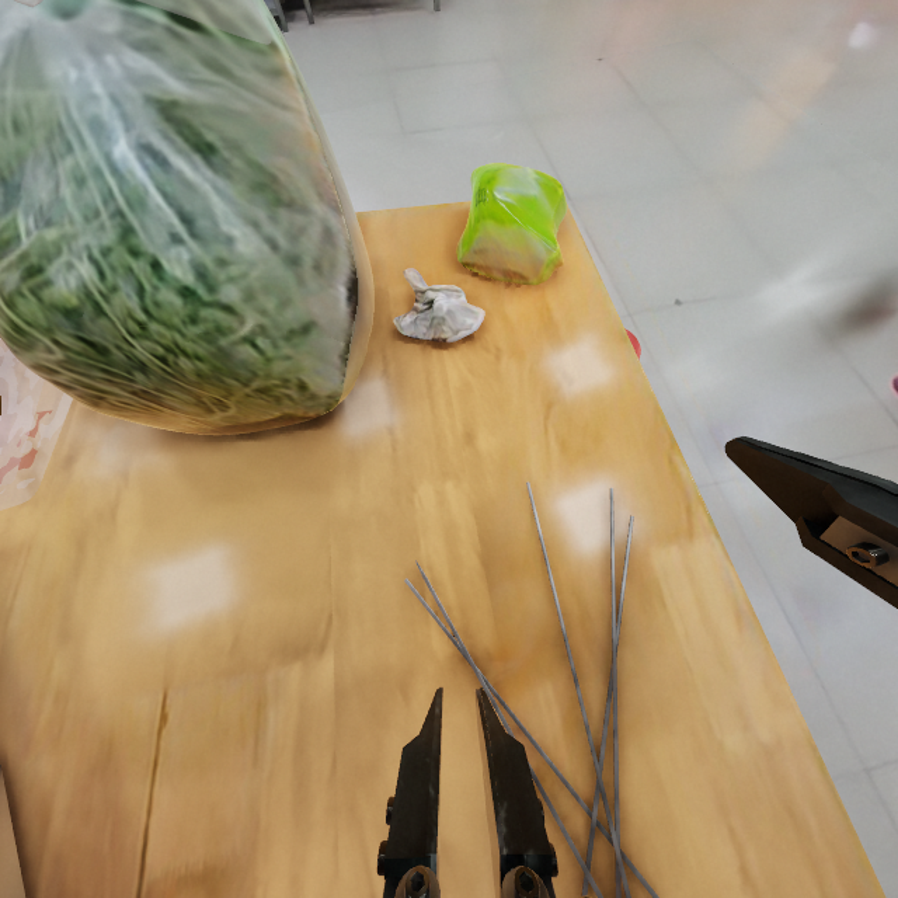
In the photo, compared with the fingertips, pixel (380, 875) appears lower.
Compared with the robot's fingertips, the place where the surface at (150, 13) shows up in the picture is higher.
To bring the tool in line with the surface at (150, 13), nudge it left.
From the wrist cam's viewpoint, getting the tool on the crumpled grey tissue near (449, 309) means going up.
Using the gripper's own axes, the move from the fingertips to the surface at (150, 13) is 16 cm left, 34 cm up and 1 cm forward.
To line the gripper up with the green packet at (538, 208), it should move 8 cm right and 34 cm up.
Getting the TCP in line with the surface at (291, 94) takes 11 cm left and 34 cm up.
